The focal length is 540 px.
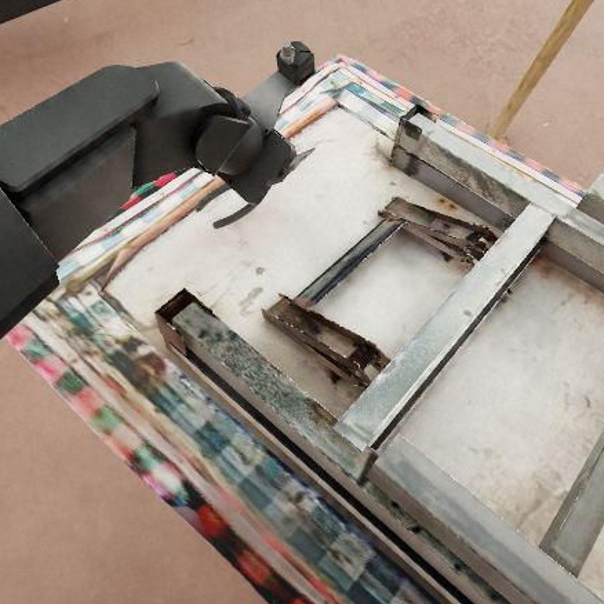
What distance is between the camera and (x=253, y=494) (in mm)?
445

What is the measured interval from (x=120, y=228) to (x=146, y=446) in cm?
23.7

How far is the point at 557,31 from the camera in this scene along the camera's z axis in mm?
1160

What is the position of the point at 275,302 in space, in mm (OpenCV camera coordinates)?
(-26, 1, 526)

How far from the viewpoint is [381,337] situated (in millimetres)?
533

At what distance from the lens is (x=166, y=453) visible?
456 mm

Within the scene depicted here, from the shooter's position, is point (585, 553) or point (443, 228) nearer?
point (585, 553)

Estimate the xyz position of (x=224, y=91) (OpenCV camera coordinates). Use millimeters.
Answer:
(-65, -176, 451)

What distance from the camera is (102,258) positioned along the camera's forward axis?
1.815 ft

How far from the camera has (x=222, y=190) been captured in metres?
0.576

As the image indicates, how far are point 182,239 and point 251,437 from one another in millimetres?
230

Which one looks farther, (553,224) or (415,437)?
(553,224)

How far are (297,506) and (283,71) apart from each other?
1.231 feet

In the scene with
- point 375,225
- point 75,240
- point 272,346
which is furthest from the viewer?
point 375,225

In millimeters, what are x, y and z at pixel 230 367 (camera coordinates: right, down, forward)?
(-57, 52, 435)

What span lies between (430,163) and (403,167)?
42 millimetres

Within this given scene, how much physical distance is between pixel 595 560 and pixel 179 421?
0.357 m

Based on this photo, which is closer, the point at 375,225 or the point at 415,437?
the point at 415,437

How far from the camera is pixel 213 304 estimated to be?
0.541 metres

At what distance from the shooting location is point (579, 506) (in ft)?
1.191

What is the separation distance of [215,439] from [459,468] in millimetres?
211

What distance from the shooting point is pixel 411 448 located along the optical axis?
0.369 metres

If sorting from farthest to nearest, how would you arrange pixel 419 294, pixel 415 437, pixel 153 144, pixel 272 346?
pixel 419 294
pixel 272 346
pixel 415 437
pixel 153 144
